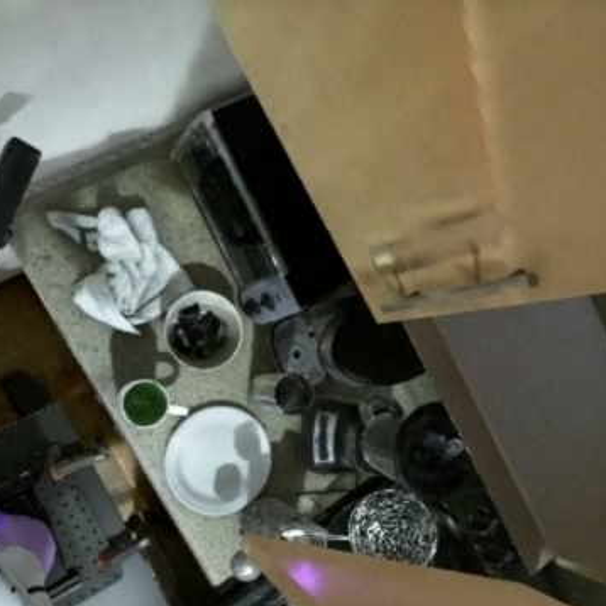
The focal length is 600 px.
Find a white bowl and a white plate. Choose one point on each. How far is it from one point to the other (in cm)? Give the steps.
White bowl: pixel (225, 310), depth ≈ 122.0 cm
White plate: pixel (209, 468), depth ≈ 123.9 cm
Offset across the image ≈ 32.5 cm
Depth offset = 123.9 − 122.0 = 1.9 cm
Distance = √(offset across the image² + depth offset²) = √(32.5² + 1.9²) = 32.6 cm
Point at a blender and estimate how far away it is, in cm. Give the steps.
Location: (330, 449)
Edges: (330, 396), (331, 473)
Apparent size = √((331 − 330)² + (473 − 396)²) = 77 px
Actual size ≈ 16.1 cm
Depth = focal length × actual size ÷ apparent size = 600 × 16.1 ÷ 77 = 125.5 cm
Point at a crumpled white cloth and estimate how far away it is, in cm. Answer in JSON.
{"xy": [134, 261], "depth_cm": 116.7}
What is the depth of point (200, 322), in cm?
122.9
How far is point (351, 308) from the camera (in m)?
1.039
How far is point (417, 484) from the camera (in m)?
1.015
